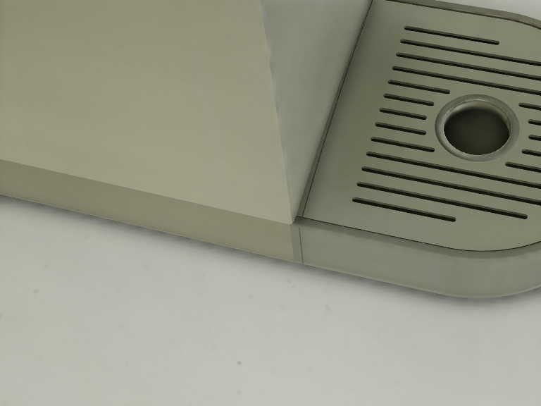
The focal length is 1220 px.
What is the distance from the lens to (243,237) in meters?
0.422

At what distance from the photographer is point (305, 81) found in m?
0.380

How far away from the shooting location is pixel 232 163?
15.05 inches

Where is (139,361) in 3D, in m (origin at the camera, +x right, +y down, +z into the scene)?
(-0.045, 0.054, 0.415)

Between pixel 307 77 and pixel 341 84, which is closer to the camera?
pixel 307 77

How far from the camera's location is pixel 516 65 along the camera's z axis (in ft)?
1.420

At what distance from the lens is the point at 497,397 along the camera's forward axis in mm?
397

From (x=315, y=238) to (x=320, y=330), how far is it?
0.033m

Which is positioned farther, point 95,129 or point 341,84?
point 341,84

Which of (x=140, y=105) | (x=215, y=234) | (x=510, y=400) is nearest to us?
(x=140, y=105)

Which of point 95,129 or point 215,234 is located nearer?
point 95,129

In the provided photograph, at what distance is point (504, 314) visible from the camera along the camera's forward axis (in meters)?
0.413

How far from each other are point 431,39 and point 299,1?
0.340ft

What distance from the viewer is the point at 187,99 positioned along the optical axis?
36.0cm

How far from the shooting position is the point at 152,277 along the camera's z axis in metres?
0.433

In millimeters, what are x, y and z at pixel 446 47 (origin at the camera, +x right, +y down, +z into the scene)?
(64, -56, 441)

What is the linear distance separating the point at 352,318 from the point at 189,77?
0.113 meters

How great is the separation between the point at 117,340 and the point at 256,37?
14.1 centimetres

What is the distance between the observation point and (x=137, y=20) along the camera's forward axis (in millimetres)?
335

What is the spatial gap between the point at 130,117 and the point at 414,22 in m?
0.126

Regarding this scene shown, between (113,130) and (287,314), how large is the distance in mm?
89

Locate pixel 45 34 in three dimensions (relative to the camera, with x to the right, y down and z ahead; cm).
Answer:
(-6.6, -4.9, 35.4)

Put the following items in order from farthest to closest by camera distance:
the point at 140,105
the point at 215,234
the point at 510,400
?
the point at 215,234, the point at 510,400, the point at 140,105
